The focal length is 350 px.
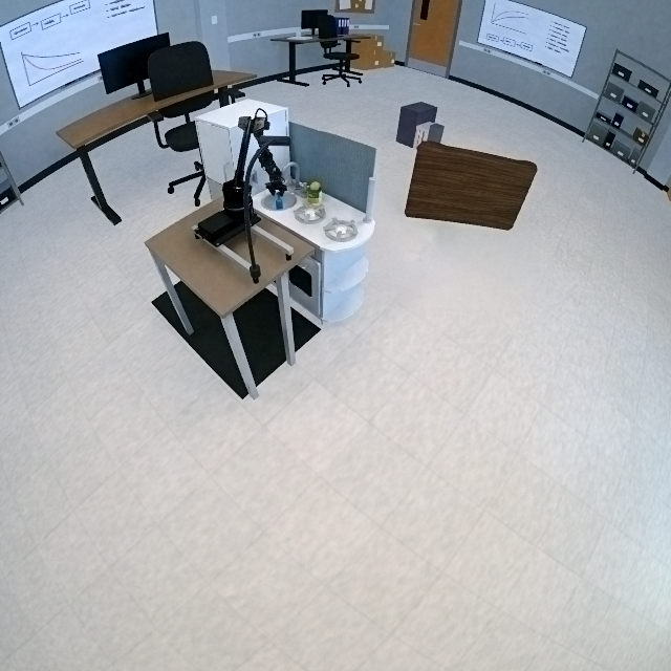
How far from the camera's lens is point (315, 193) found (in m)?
1.42

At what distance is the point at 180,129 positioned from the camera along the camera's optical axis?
2074 mm

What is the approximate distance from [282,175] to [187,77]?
60.88 inches

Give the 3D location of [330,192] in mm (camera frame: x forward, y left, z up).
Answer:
(1486, 21, 649)

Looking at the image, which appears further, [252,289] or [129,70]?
[129,70]

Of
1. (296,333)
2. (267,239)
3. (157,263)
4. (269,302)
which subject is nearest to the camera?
(267,239)

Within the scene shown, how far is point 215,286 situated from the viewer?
1028 mm

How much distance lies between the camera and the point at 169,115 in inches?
78.58

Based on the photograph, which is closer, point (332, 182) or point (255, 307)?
point (332, 182)

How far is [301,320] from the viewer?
5.599ft

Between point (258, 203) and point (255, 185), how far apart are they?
100mm

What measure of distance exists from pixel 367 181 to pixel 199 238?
0.69 m

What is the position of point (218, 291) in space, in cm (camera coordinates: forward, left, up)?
(101.6, 35.7, 13.3)

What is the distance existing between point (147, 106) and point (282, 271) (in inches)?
77.20

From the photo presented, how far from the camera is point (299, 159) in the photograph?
1475 mm

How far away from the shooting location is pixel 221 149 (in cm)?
128.0

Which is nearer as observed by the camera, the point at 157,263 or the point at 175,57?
the point at 157,263

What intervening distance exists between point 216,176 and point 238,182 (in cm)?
53.1

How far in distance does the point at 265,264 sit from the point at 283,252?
0.08 m

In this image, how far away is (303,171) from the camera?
1.51 metres

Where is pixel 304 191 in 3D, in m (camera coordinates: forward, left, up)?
(1.476, 0.140, 0.652)

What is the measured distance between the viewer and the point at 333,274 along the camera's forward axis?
4.853 feet

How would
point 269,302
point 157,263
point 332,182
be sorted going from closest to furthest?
point 157,263 < point 332,182 < point 269,302
